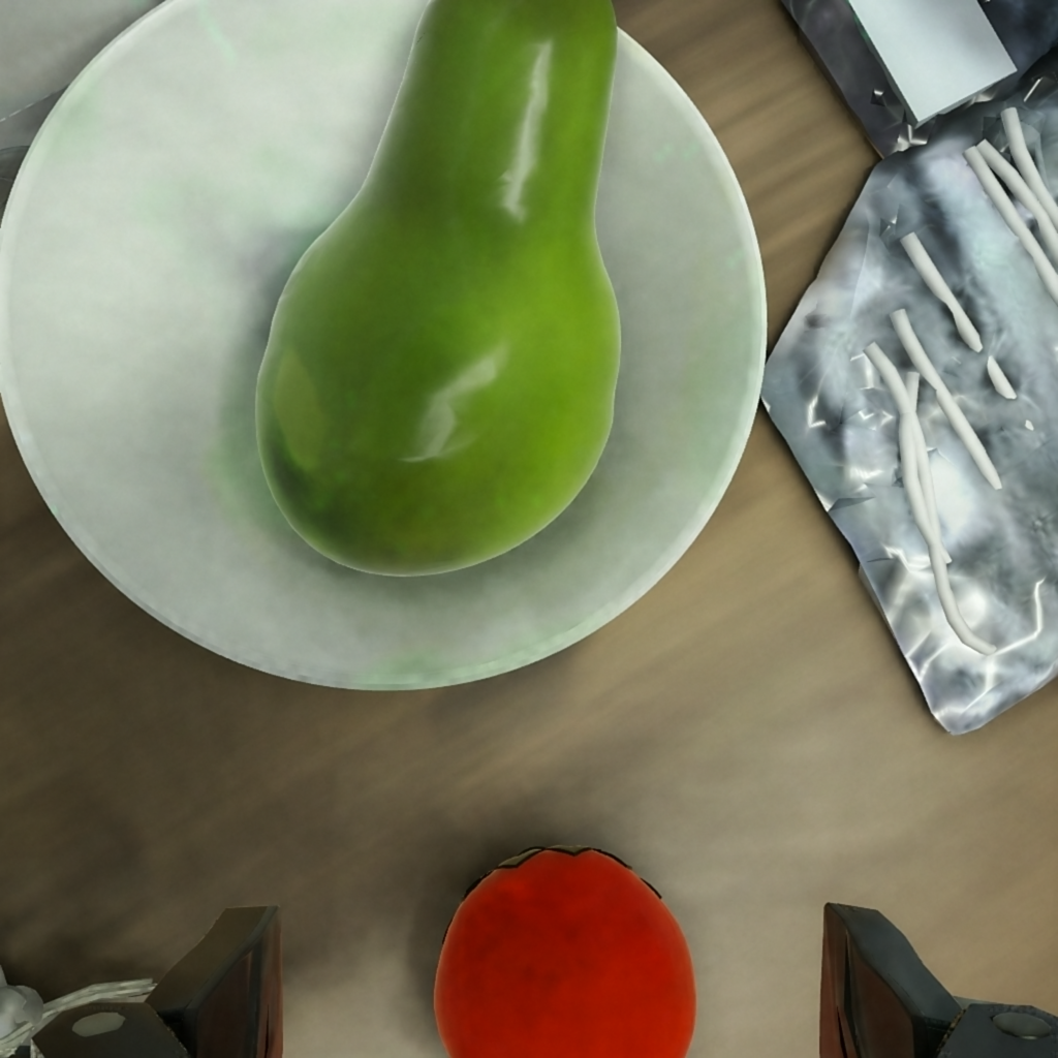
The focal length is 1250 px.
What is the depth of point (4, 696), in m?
0.237
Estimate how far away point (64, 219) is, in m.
0.201
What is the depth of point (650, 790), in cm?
24.8
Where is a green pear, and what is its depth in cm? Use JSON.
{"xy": [435, 275], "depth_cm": 18.5}
